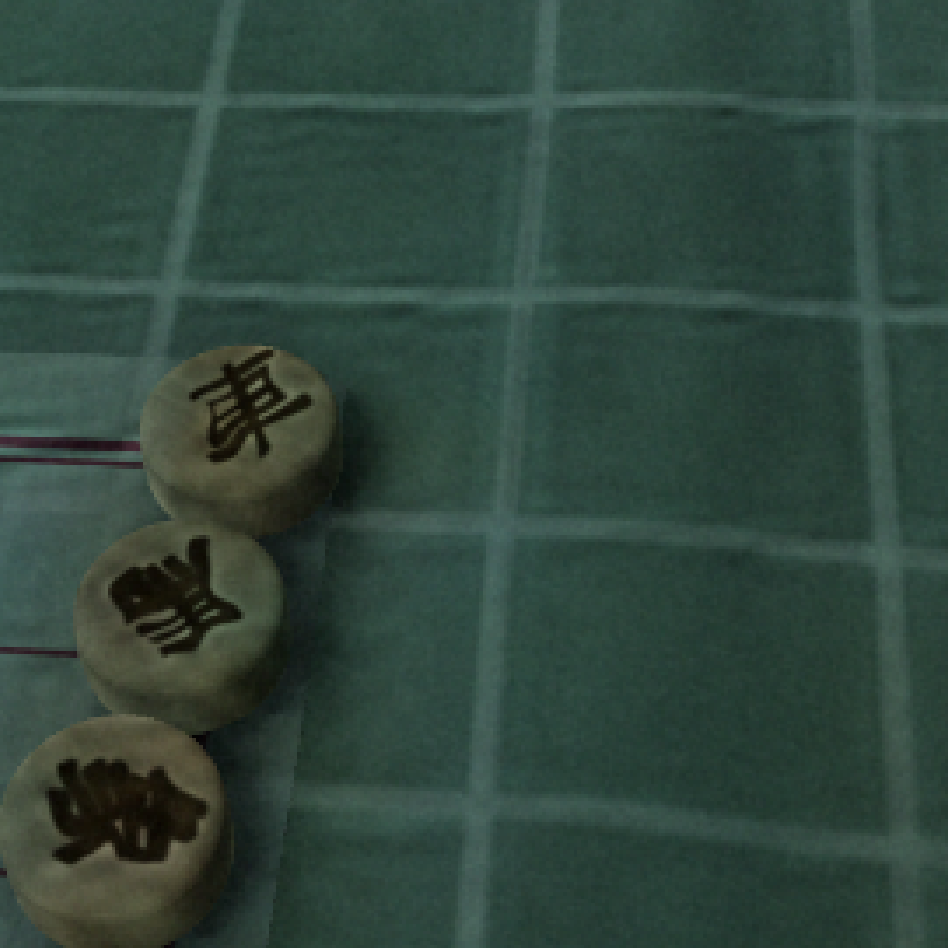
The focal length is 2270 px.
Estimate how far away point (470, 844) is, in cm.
24.9
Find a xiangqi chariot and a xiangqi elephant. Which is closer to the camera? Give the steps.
Xiangqi chariot: pixel (236, 418), depth ≈ 28.1 cm
Xiangqi elephant: pixel (124, 876), depth ≈ 23.8 cm
Comparison: 23.8 < 28.1
Closer: xiangqi elephant
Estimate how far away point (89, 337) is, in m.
0.31
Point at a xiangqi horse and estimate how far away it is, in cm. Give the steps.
Pixel: (183, 606)
Edges: (77, 653), (286, 601)
Span in the image = √((286 − 77)² + (653 − 601)²) = 215 px
Actual span ≈ 2.5 cm
Distance from the camera = focal length × actual span ÷ span in the image = 2270 × 2.5 ÷ 215 = 26.4 cm
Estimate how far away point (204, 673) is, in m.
0.25
